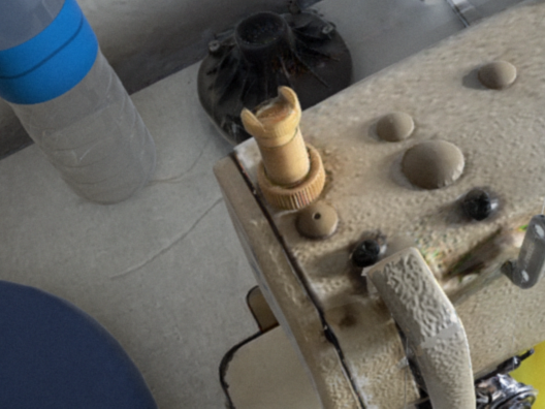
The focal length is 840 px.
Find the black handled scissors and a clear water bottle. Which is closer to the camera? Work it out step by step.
Black handled scissors: pixel (469, 16), depth ≈ 57.4 cm
Clear water bottle: pixel (2, 14), depth ≈ 41.6 cm
Depths: 41.6 < 57.4
Closer: clear water bottle
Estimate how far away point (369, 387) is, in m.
0.251
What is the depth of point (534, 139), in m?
0.242
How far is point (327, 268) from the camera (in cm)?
23.2
